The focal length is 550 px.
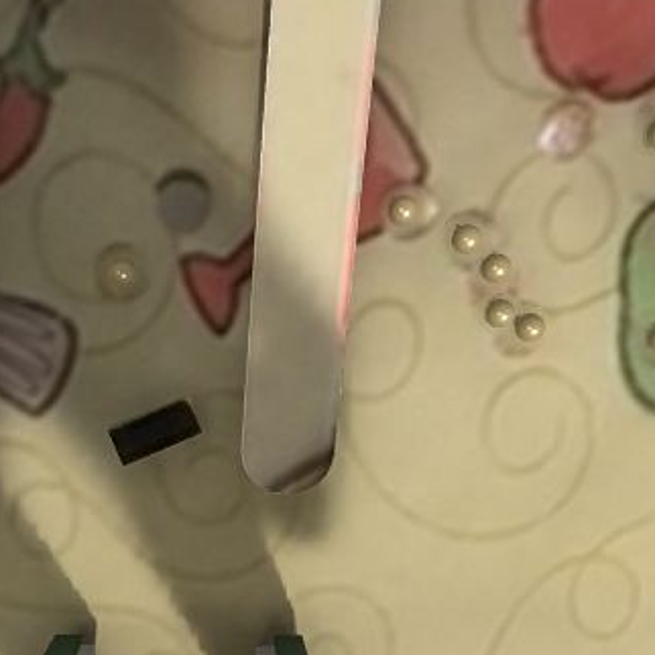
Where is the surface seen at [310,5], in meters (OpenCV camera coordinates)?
(-0.004, -0.042, 0.076)

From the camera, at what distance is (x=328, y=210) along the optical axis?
79 mm

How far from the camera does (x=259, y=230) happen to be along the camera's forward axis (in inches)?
3.07

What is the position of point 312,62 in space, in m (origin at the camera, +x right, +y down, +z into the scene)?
(-0.003, -0.035, 0.077)

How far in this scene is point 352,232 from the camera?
8.0 cm

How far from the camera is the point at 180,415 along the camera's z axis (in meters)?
0.080

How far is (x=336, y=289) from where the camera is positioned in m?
0.081

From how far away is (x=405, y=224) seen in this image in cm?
8.5

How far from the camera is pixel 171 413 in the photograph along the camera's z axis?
0.261 ft

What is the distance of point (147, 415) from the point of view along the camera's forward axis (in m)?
0.079

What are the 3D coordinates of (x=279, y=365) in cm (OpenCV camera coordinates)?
(-0.8, 0.6, 8.0)

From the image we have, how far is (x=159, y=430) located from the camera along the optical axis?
8.0 centimetres
